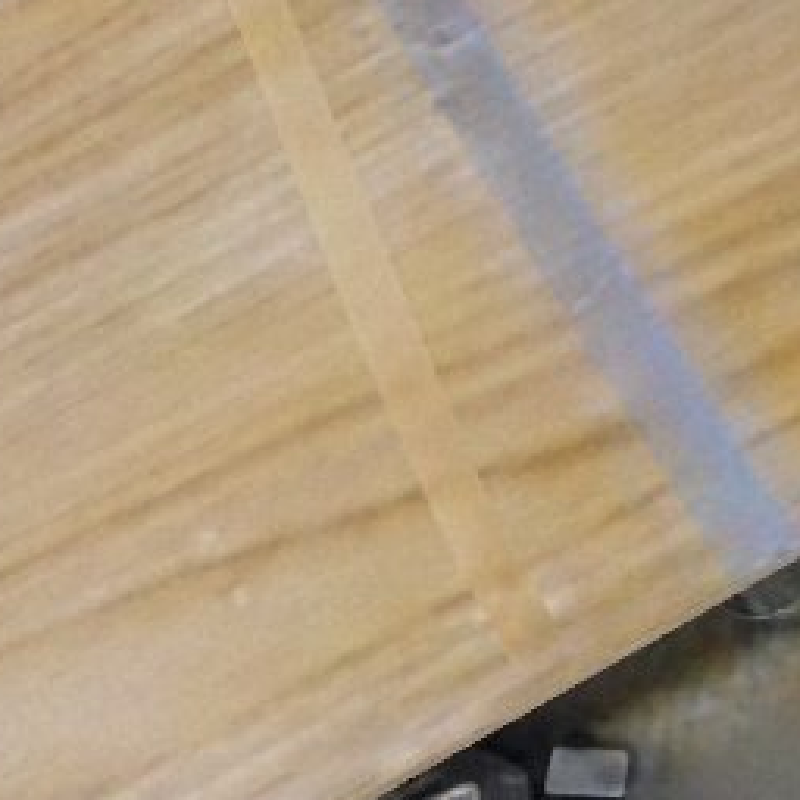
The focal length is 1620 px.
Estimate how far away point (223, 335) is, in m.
0.382
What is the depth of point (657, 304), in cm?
38.3
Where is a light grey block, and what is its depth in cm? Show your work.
Position in the image: (592, 773)
Edges: (546, 771), (627, 771)
Size in pixels = 627 - 546 = 81 px
Physical size: about 6.0 cm
Depth = focal length * physical size / size in pixels = 1620 * 6.0 / 81 = 120.0 cm
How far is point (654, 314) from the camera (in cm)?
38.3
